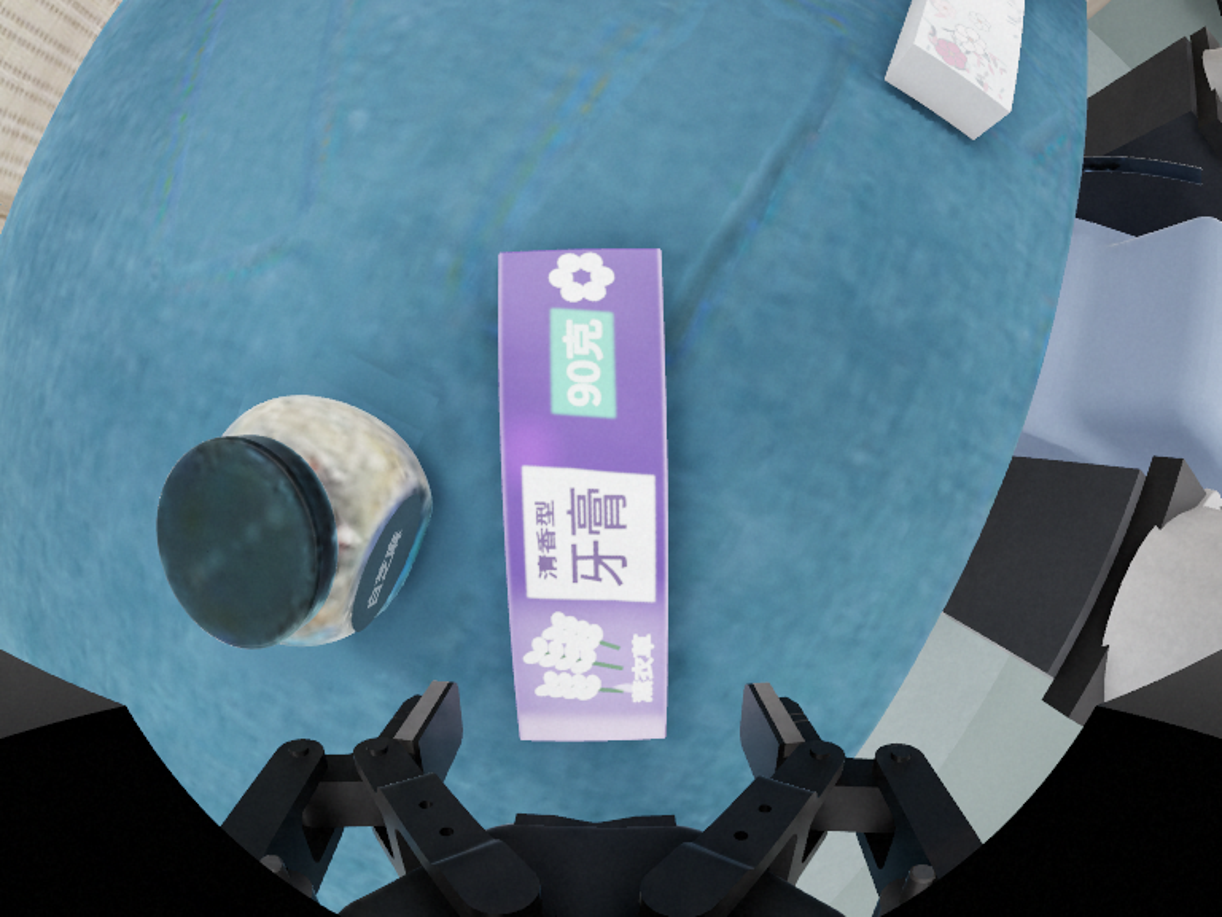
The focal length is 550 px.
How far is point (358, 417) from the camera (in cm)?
18.1
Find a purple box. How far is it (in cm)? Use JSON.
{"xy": [551, 343], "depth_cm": 18.7}
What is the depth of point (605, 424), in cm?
18.9
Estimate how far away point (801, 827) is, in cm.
8.3
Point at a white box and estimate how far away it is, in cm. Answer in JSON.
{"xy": [957, 66], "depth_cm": 17.7}
